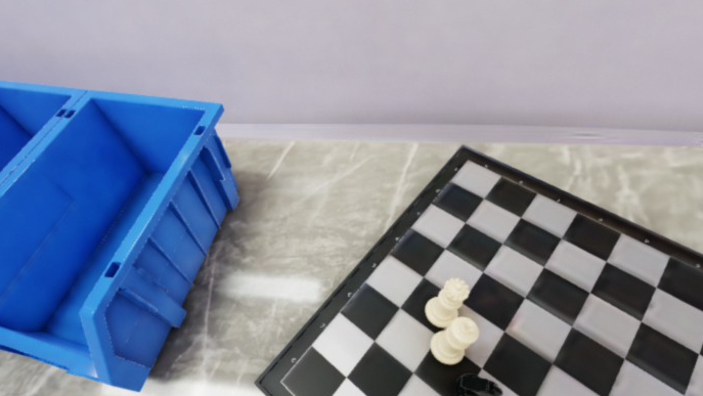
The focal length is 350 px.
Camera distance of the point at <255, 69>? 39.9 centimeters
The point at <563, 201> is less than 20 centimeters from camera, true? No
nearer the camera? the point at <644, 245> or the point at <649, 340> The point at <649, 340>
